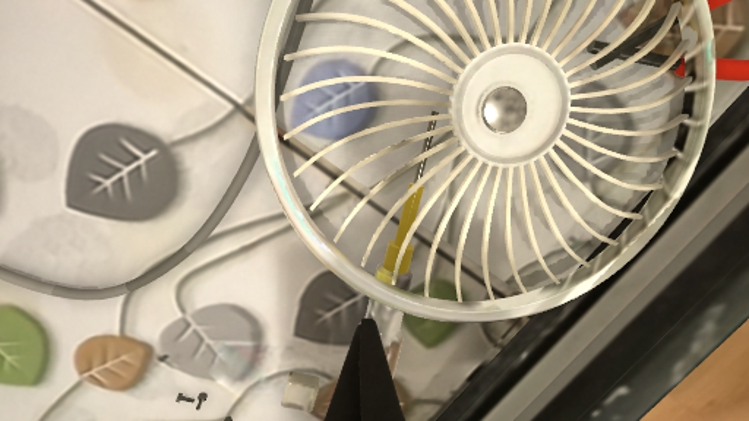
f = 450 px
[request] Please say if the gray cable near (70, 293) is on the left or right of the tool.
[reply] Left, that's it.
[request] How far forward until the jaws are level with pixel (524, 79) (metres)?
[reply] About 0.09m, forward only.
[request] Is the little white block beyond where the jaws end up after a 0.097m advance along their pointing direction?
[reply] No
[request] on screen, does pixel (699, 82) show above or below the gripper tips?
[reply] Pixel (699, 82) appears above the gripper tips in the 2D image.
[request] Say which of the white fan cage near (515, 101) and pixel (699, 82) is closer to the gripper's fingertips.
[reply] The white fan cage near (515, 101) — that one's closer.
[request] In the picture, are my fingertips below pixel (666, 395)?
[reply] No.
